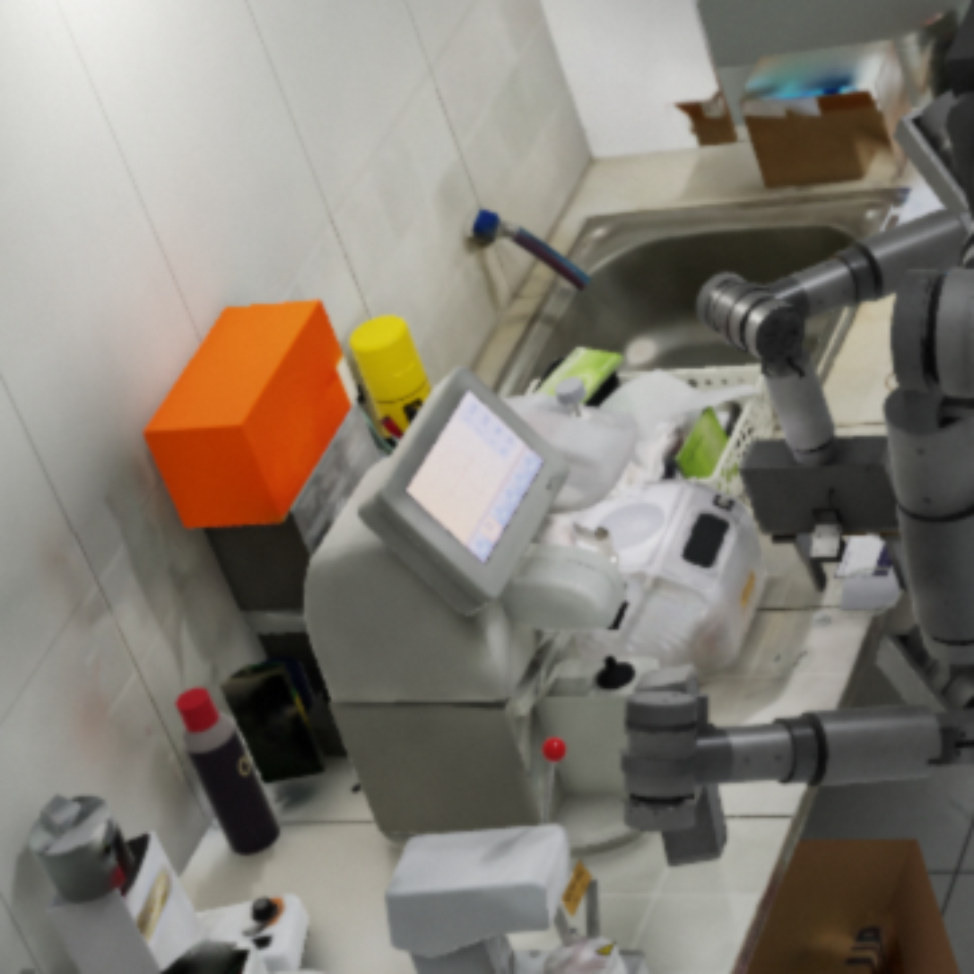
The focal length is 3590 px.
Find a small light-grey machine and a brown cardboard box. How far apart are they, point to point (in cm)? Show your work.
Small light-grey machine: at (493, 881), depth ≈ 297.9 cm
Brown cardboard box: at (819, 130), depth ≈ 412.0 cm
Offset across the image ≈ 83.7 cm
Depth offset = 412.0 − 297.9 = 114.1 cm
Straight-line distance = √(offset across the image² + depth offset²) = √(83.7² + 114.1²) = 141.5 cm
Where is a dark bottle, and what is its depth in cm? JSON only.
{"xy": [227, 754], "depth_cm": 338.7}
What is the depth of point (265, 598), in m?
3.557
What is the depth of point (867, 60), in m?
4.109
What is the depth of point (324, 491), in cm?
353.0
